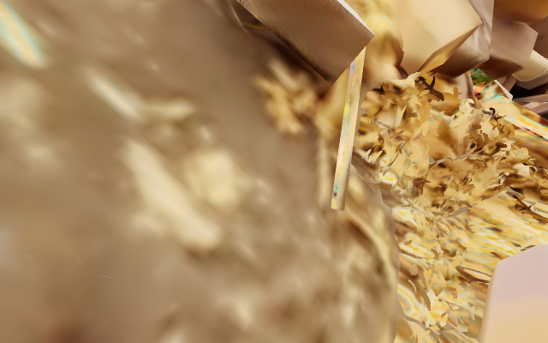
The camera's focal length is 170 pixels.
> From where this photo was taken, how far away is the surface at (413, 337)?
A) 18.1 cm
B) 11.2 cm
B) 11.2 cm
> From where this photo was taken, how far away is the surface at (449, 285)?
A) 3.2 cm
B) 13.4 cm
C) 6.5 cm
D) 1.5 cm
B) 13.4 cm
> From where this photo was taken, how far away is the surface at (503, 202)?
A) 12.0 cm
B) 17.5 cm
C) 25.6 cm
D) 37.5 cm
B) 17.5 cm
> From where this photo was taken, how far away is the surface at (407, 148)?
A) 30.2 cm
B) 4.2 cm
C) 8.2 cm
D) 15.7 cm
D) 15.7 cm
> From where this photo was taken, how far away is the surface at (476, 342)?
A) 12.3 cm
B) 26.9 cm
C) 18.2 cm
D) 39.8 cm
A) 12.3 cm
> From where this photo was taken, how far away is the surface at (538, 263)?
A) 0.9 cm
B) 0.6 cm
C) 1.5 cm
D) 2.5 cm
D) 2.5 cm
> What's the distance from my viewpoint to the surface at (426, 113)?
A) 3.7 cm
B) 7.4 cm
C) 14.7 cm
D) 29.2 cm
C) 14.7 cm
> how far is the surface at (449, 285) from the surface at (503, 202) in real life
A) 12.0 cm
B) 21.1 cm
A) 12.0 cm
